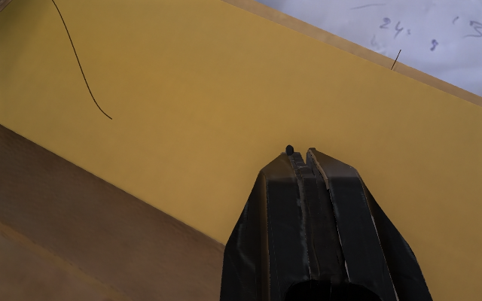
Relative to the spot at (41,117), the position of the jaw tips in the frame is lower.
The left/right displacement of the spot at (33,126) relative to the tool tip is 8 cm left.
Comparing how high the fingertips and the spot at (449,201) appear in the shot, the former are higher.
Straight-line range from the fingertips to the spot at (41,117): 8 cm.
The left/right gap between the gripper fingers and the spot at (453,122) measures 4 cm right.
